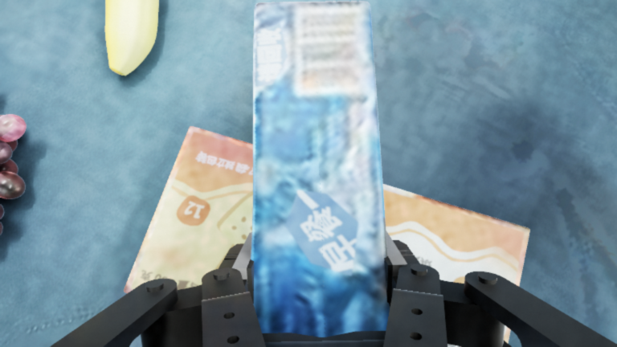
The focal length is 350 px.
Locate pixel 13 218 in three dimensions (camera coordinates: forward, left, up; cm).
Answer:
(24.1, 20.1, -3.0)

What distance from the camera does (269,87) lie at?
0.445 ft

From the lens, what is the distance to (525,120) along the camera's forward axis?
0.825 feet

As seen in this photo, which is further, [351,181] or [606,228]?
[606,228]

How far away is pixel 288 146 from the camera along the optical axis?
0.430 ft

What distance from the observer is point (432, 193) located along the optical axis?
0.795 ft

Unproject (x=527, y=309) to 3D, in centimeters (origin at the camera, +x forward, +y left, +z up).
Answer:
(8.9, -5.5, -3.4)

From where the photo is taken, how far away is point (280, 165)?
0.13m

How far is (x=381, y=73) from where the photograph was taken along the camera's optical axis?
0.26 metres

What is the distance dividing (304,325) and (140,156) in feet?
0.61

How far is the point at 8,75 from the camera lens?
10.22 inches

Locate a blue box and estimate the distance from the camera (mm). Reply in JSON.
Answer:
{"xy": [313, 253], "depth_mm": 123}

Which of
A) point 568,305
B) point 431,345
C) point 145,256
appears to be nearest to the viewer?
point 431,345

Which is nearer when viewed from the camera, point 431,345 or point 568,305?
point 431,345

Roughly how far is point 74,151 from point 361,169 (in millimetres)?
220

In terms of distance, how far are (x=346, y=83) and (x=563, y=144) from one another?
200mm

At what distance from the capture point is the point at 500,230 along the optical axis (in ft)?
0.63

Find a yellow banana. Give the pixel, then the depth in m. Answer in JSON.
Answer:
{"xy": [127, 34], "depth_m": 0.235}

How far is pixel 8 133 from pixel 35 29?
0.311ft
